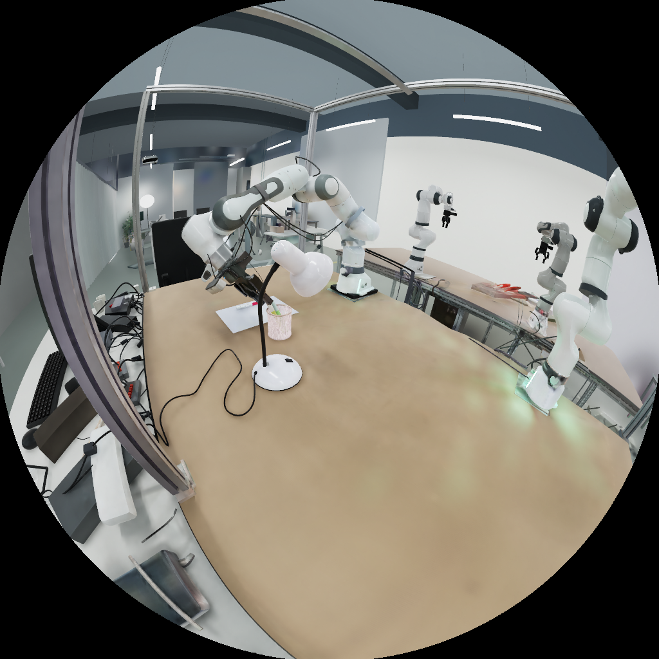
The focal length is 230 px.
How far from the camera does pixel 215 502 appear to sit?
0.294 m

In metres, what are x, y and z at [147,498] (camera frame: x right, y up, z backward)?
(-0.356, -0.329, -0.256)

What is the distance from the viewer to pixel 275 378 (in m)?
0.568

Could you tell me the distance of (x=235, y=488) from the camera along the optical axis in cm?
33.0

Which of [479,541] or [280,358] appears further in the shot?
[280,358]

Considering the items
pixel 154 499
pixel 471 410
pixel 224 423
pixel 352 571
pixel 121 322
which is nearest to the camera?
pixel 352 571

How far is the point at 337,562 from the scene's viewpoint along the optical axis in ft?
0.758

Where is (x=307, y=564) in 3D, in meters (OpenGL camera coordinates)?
(-0.035, -0.373, -0.225)

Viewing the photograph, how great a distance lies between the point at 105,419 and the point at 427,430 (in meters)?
0.616

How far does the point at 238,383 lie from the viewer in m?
0.569

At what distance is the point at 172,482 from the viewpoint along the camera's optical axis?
27.4cm

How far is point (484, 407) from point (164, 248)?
7.287 feet

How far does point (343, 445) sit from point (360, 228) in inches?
34.25

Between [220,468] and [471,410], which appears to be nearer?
[220,468]

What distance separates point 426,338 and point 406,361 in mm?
211

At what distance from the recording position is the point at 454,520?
11.19 inches

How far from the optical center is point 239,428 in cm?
45.0
